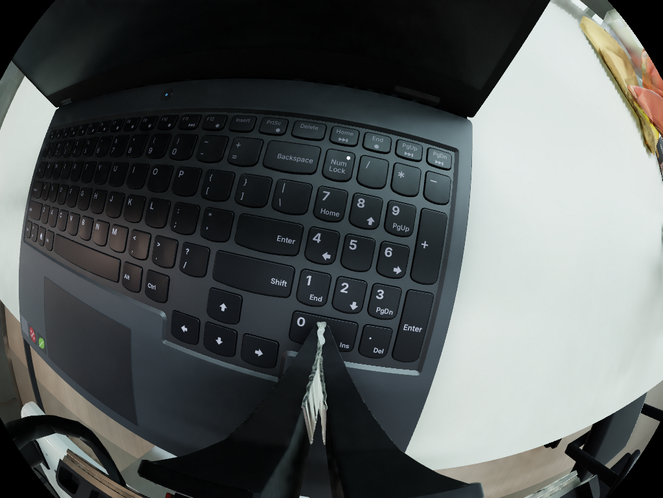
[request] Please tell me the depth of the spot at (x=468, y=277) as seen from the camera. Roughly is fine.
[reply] About 13 cm.
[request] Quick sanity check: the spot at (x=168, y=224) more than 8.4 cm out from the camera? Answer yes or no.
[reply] Yes.
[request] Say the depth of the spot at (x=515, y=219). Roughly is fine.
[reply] About 13 cm.
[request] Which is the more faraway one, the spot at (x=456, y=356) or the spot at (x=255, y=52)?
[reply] The spot at (x=456, y=356).
